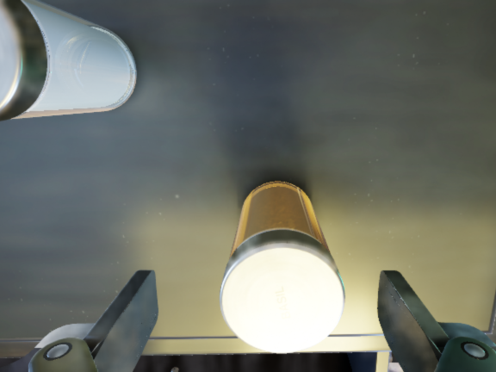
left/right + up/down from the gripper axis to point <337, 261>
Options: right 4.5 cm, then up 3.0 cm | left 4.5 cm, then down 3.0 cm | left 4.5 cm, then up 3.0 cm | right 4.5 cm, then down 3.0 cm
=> right 4.5 cm, then down 3.0 cm
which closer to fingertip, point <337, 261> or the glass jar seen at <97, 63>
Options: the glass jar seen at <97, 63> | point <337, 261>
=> point <337, 261>
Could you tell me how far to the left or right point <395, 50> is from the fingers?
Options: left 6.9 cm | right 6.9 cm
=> right 6.9 cm
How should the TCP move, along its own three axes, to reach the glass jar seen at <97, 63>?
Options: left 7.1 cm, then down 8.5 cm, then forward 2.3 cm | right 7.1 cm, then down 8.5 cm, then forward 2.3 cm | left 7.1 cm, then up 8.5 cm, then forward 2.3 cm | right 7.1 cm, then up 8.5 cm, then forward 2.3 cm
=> left 7.1 cm, then up 8.5 cm, then forward 2.3 cm
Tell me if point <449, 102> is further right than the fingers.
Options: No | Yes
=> Yes
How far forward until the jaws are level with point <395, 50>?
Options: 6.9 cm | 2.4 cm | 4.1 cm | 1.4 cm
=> 6.9 cm
